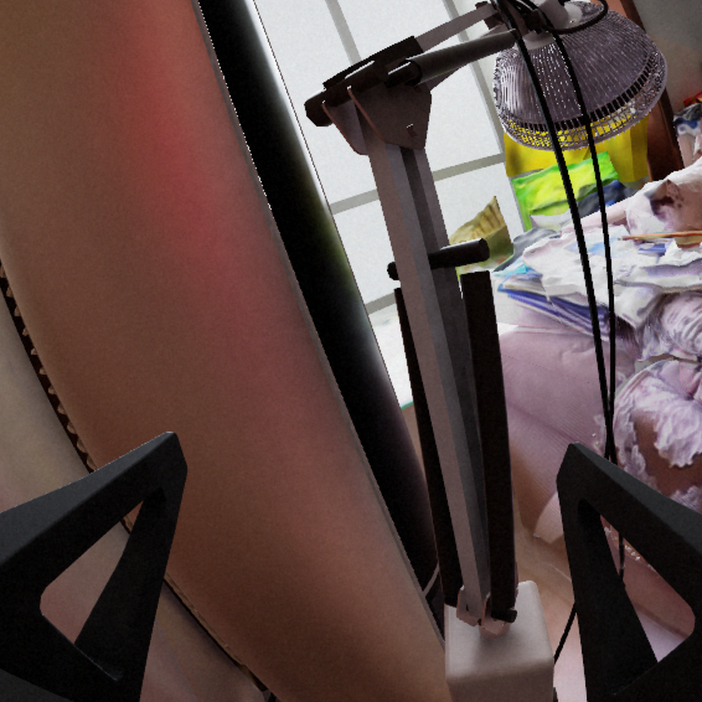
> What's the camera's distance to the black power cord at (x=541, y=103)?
Roughly 251 millimeters from the viewpoint.
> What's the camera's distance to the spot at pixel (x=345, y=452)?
Roughly 407 millimeters from the viewpoint.
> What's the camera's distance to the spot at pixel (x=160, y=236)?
Roughly 306 millimeters from the viewpoint.
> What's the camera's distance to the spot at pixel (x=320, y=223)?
Roughly 406 millimeters from the viewpoint.
